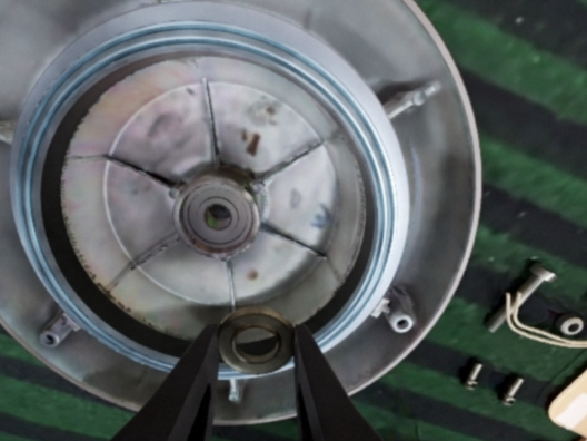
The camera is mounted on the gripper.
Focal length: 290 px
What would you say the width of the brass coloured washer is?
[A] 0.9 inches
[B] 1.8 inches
A
